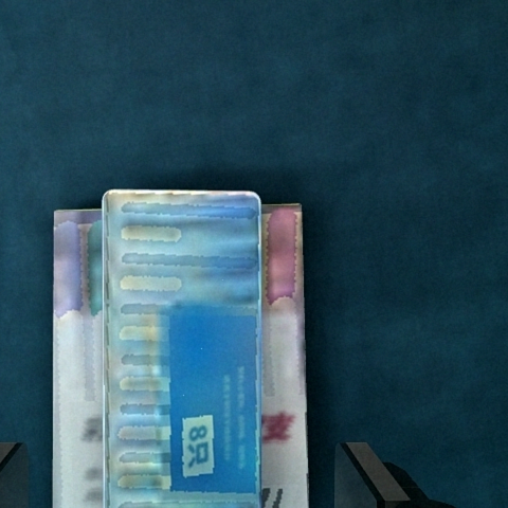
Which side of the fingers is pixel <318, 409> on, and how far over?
0.050 metres to the right
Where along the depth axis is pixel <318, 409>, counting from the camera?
~0.257 metres
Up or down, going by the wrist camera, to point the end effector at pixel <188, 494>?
Down
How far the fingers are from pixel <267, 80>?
~0.148 metres
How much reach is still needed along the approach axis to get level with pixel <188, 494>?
~0.059 metres
